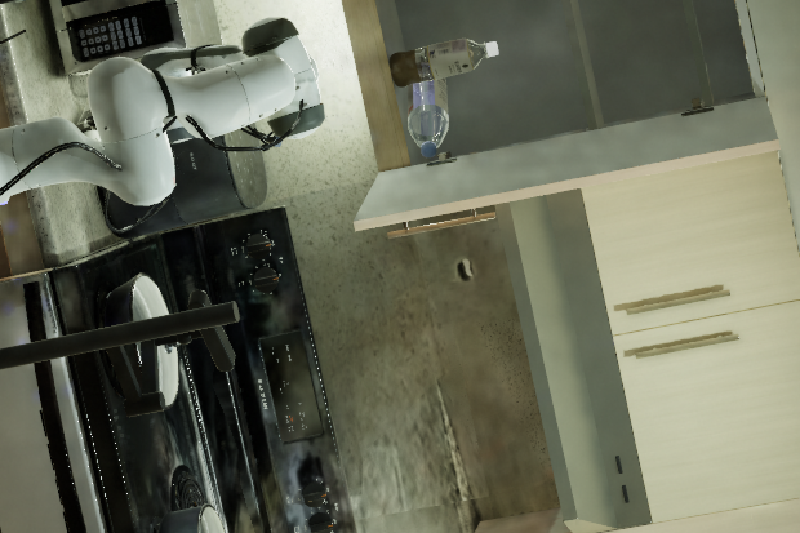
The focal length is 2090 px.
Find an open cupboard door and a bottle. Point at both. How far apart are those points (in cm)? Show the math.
Open cupboard door: at (681, 149), depth ≈ 375.6 cm
Bottle: at (470, 57), depth ≈ 414.2 cm
Offset in the image plane ≈ 40.3 cm
Depth offset = 414.2 - 375.6 = 38.6 cm
Distance = √(offset in the image plane² + depth offset²) = √(40.3² + 38.6²) = 55.8 cm
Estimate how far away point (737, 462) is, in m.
4.104
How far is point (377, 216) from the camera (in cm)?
380.7
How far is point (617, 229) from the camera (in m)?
4.098
